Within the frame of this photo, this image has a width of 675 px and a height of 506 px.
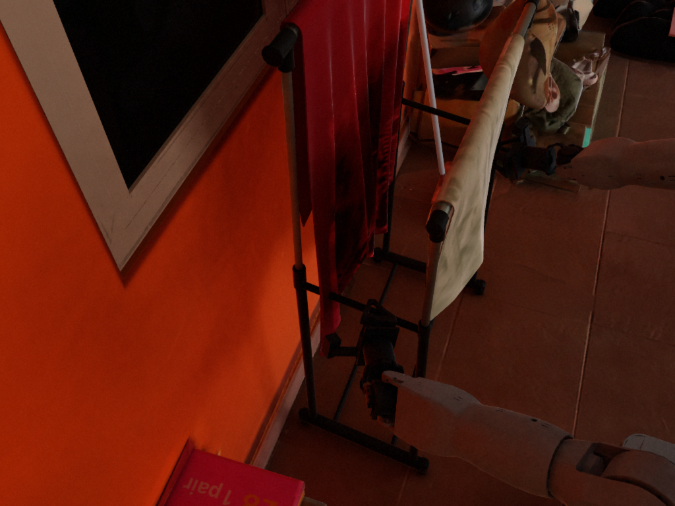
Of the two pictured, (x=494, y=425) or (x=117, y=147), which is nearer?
(x=117, y=147)

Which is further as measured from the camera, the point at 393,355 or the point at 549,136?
the point at 549,136

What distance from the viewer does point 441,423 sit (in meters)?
1.018

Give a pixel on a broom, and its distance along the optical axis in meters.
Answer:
(425, 58), 1.947 meters

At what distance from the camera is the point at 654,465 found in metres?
0.835

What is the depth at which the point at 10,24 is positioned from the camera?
62.1 centimetres

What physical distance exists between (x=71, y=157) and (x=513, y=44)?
2.812ft

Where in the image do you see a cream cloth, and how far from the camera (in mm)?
(481, 145), 1084 mm

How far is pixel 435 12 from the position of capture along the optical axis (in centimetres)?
222.0

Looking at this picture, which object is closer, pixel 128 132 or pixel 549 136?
pixel 128 132

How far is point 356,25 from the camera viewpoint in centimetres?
105.8

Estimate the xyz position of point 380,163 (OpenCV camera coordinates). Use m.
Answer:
(0.104, -0.214, 1.565)

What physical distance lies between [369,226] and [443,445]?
0.562 metres

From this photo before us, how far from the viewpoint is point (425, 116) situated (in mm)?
2489

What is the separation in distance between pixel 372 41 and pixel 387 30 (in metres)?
0.119

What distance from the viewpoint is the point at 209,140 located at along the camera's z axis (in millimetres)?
1070

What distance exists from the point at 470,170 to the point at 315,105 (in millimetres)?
267

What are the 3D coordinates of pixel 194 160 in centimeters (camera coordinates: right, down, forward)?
(-22.7, -14.7, 103.7)

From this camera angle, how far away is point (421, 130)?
100.09 inches
